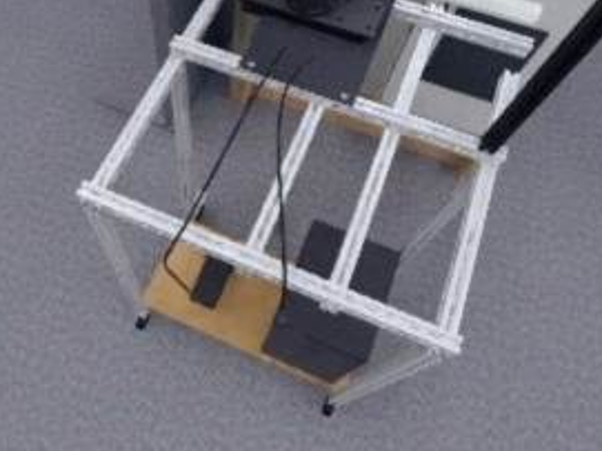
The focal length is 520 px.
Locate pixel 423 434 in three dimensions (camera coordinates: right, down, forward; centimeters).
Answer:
(23.8, 43.6, 118.3)

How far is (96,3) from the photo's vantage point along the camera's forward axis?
1530 mm

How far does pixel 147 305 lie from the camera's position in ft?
3.602

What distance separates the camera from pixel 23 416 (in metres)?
1.043

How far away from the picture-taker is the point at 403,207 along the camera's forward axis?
1399 mm

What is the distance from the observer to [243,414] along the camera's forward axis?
1.130 meters

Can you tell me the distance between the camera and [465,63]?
1.101 metres

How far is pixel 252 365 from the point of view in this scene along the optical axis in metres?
1.174

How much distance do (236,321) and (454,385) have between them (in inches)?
19.56

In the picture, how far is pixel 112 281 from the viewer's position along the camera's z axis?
3.911 ft

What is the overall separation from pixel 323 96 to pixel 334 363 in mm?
474

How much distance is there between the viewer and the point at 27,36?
144.0cm

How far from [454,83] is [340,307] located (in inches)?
28.52

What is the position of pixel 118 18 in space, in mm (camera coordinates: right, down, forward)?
(-566, -635, 1517)

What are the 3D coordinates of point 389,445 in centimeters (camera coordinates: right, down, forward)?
(16.9, 45.6, 116.1)
